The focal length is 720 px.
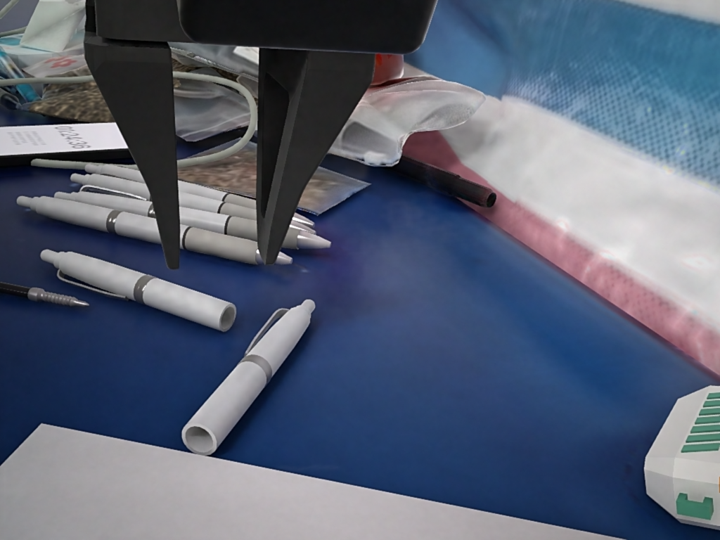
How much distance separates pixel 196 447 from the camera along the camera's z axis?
0.701 ft

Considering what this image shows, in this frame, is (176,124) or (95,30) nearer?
(95,30)

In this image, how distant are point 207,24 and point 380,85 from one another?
437 millimetres

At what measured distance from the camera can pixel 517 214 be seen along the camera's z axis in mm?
437

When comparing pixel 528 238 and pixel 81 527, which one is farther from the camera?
pixel 528 238

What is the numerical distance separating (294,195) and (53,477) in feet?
0.342

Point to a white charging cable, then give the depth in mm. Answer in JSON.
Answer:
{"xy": [242, 142], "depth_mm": 467}

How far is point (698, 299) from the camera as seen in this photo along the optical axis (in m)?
0.328

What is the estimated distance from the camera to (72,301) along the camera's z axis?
0.282 metres

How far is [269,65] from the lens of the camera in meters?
0.229

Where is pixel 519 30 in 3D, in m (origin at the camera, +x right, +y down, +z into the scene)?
(0.112, -0.167, 0.501)

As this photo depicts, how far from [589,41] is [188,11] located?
14.98 inches

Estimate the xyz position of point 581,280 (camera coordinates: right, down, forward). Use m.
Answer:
(0.119, 0.005, 0.385)

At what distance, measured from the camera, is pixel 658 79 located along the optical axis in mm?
391

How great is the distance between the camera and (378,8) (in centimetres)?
11.5

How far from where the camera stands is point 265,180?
0.239 metres

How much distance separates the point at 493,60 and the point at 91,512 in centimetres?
47.2

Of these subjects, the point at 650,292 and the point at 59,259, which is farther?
the point at 650,292
